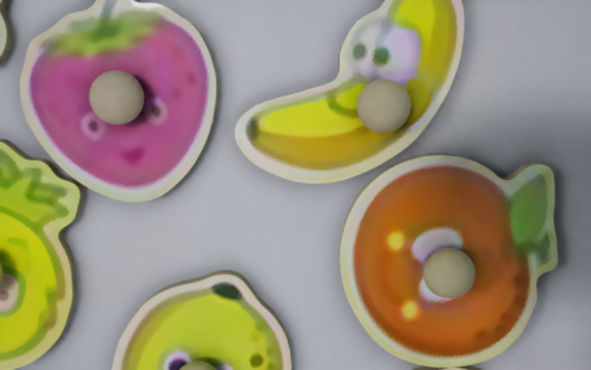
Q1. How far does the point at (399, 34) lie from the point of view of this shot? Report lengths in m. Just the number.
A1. 0.169

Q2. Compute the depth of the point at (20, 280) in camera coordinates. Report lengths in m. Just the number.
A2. 0.182

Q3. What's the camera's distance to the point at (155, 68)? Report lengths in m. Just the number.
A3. 0.171

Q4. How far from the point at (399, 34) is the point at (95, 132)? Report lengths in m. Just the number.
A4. 0.080

